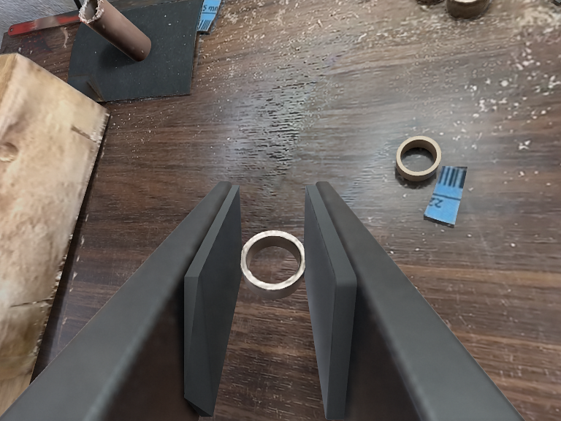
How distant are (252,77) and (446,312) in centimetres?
17.9

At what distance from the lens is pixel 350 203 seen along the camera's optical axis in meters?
0.17

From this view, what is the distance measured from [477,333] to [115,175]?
25.0cm

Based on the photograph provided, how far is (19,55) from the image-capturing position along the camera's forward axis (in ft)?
0.61

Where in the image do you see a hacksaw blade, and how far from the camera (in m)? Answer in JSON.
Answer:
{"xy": [53, 22], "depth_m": 0.289}

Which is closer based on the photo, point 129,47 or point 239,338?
point 239,338

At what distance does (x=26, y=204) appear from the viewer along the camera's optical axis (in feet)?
0.65

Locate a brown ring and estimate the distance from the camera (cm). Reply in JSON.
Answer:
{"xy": [286, 288], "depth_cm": 9.0}

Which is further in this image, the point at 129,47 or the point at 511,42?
the point at 129,47

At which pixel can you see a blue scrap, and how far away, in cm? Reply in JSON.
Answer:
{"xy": [210, 11], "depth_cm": 22.5}

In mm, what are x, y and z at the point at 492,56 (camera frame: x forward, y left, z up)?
(157, -108, 78)

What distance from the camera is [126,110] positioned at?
243mm

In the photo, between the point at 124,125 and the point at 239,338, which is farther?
the point at 124,125

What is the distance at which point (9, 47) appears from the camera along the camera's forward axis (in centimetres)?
31.4

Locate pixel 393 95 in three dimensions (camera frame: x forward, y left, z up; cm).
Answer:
(17.2, -6.3, 6.4)

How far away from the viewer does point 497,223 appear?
0.15 m

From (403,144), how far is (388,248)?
0.05 m

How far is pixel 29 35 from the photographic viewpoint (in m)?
0.30

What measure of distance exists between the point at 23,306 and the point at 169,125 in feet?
0.50

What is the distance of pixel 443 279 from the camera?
150 mm
